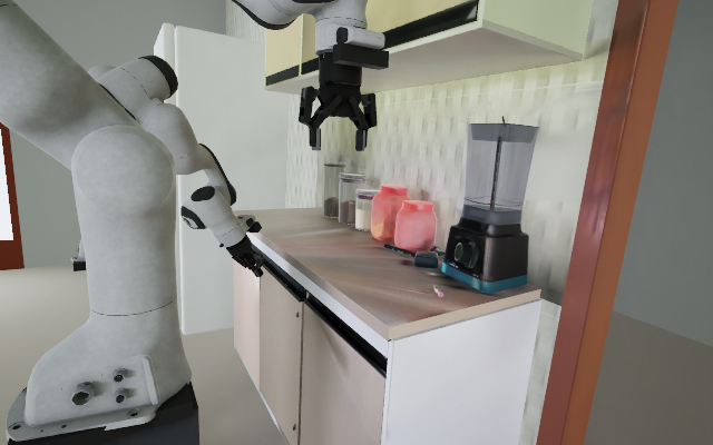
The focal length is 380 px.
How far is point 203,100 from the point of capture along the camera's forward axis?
202.7 centimetres

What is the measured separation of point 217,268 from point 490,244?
5.888 feet

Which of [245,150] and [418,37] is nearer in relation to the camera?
[418,37]

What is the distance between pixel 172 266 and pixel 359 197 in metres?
1.006

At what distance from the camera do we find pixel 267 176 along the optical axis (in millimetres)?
2296

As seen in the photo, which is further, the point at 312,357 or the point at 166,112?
the point at 312,357

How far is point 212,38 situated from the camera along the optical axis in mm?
1989

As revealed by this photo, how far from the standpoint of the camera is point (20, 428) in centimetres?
47.1

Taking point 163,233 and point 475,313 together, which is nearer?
point 163,233

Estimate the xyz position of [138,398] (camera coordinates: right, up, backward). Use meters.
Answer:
(-0.300, -0.244, -0.518)

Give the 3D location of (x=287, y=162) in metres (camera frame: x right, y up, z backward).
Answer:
(-0.441, 0.384, -2.422)

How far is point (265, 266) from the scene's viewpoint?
1350 mm

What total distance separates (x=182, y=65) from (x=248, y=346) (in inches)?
57.29

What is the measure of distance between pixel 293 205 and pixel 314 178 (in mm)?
353

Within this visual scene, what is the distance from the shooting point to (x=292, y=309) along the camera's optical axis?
117.5 centimetres

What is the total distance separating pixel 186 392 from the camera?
55.9 cm

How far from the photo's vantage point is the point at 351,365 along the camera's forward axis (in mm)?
870

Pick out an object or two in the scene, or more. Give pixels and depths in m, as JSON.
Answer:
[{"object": "black blender", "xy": [467, 255], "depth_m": 0.918}, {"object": "small red plastic jar", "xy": [419, 236], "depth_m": 1.195}, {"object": "closed light wood cabinet door", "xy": [332, 406], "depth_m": 0.968}, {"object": "blender jug", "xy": [497, 166], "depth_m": 0.832}]
